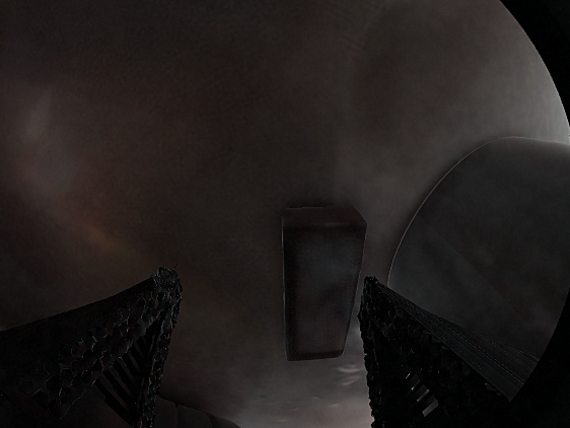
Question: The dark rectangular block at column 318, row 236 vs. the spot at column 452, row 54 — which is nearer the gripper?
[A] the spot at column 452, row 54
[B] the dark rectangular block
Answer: [B] the dark rectangular block

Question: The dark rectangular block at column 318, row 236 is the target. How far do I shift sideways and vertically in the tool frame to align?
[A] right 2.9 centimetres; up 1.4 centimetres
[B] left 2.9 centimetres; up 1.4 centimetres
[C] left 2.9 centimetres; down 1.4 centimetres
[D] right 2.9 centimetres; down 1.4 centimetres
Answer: [D] right 2.9 centimetres; down 1.4 centimetres

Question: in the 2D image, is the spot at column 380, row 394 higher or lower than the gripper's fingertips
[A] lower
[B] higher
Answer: [A] lower

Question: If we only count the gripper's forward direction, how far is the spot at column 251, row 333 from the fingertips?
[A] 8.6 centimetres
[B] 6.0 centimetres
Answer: [A] 8.6 centimetres

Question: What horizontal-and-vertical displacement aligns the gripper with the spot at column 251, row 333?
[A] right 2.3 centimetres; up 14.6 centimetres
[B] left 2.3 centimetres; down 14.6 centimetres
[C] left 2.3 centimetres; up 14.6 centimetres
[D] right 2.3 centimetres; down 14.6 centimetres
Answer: [B] left 2.3 centimetres; down 14.6 centimetres

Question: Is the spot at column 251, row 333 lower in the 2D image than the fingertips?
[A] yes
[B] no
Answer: [A] yes

